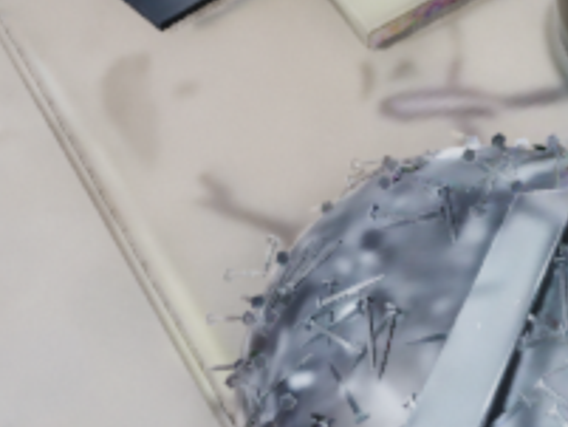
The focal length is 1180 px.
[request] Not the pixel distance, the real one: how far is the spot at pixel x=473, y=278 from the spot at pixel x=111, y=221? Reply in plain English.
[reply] About 7.6 cm.
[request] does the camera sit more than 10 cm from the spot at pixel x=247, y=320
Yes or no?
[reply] Yes
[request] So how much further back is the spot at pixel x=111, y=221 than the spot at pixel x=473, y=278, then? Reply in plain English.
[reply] 4.3 cm farther.
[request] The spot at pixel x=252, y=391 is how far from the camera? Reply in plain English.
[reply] The spot at pixel x=252, y=391 sits about 19.2 cm away.
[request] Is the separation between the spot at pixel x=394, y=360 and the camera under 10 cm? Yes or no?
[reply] No
